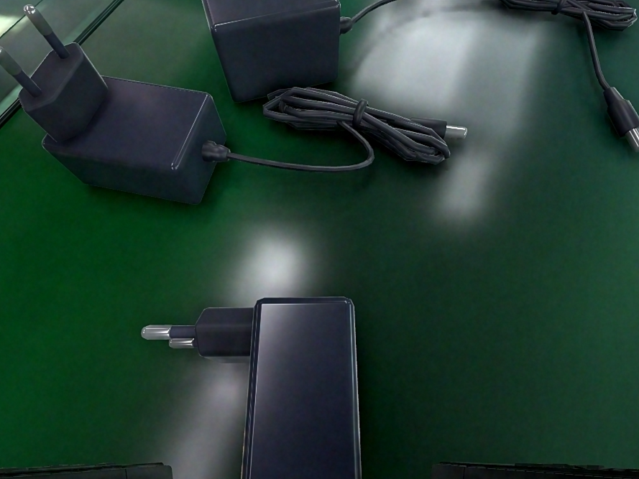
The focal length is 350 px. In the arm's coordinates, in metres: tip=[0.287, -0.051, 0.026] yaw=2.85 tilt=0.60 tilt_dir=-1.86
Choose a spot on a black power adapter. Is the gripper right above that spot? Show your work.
Black power adapter: pixel (299, 333)
Going straight down, the gripper lands at: (301, 450)
Gap right in the image ≈ -0.001 m
Gap up in the image ≈ 0.026 m
Image right, in the arm's axes = (cos(yaw), sin(yaw)) = (cos(2.85), sin(2.85)) = (-0.958, 0.287)
Image up, in the arm's axes = (-sin(yaw), cos(yaw)) = (-0.287, -0.958)
Move = gap right × image right + gap up × image up = -0.001 × (-0.958, 0.287) + 0.026 × (-0.287, -0.958) = (-0.007, -0.025) m
New position = tip + move = (0.287, -0.051) + (-0.007, -0.025) = (0.280, -0.076) m
Distance to move = √((-0.007)² + (-0.025)²) = 0.026 m
Lined up (within 0.02 m)? 0.026 ≥ 0.02, so no
